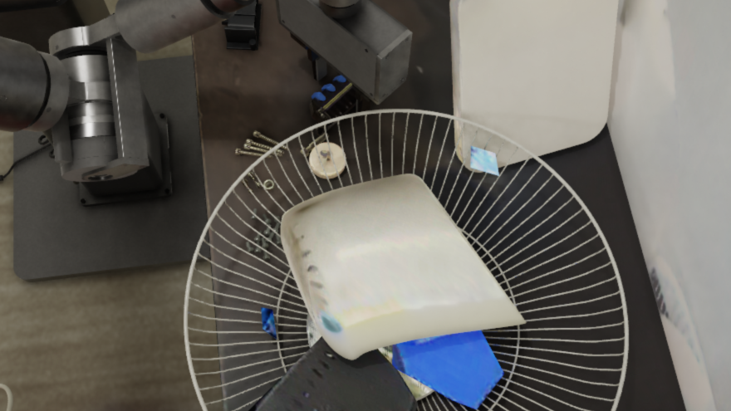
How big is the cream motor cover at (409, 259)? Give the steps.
Real span ≈ 17.4 cm
Edge pixels: (296, 283), (472, 246)
Span in the image = sqrt((472 - 296)^2 + (283 - 246)^2) = 180 px
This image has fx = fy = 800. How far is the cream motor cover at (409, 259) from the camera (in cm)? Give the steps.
Depth = focal length * real span / span in the image = 800 * 17.4 / 180 = 77.3 cm
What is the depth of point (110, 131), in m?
0.770
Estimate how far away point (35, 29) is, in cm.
110.3
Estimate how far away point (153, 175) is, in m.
1.647
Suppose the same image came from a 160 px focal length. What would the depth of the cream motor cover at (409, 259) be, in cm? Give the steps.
Depth = focal length * real span / span in the image = 160 * 17.4 / 180 = 15.5 cm
